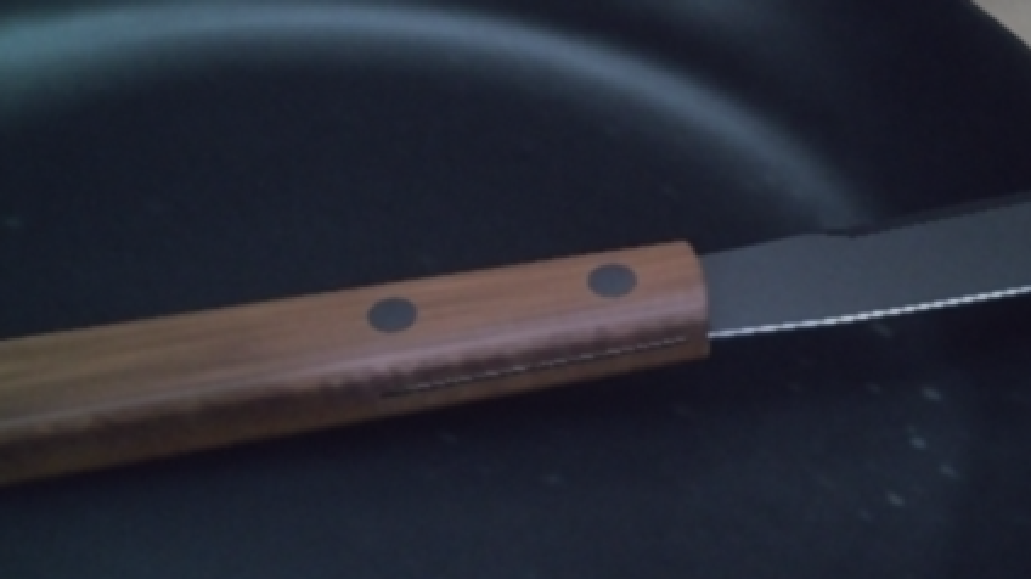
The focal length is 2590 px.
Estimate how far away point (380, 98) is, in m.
0.363
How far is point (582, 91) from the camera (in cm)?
36.6
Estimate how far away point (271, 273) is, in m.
0.335
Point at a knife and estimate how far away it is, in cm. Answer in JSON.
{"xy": [193, 400], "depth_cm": 29.7}
